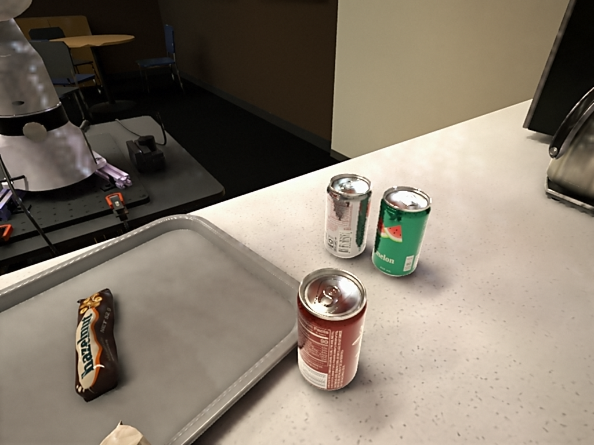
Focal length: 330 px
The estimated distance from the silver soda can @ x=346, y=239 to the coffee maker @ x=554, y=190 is 0.417 metres.
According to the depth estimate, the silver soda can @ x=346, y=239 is 0.429 metres from the camera.
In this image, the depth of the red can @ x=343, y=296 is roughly 0.265 metres.
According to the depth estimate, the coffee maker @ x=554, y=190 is 0.574 metres from the camera.
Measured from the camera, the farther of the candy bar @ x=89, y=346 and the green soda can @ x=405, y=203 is the green soda can.
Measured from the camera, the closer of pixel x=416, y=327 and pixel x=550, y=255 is pixel x=416, y=327.
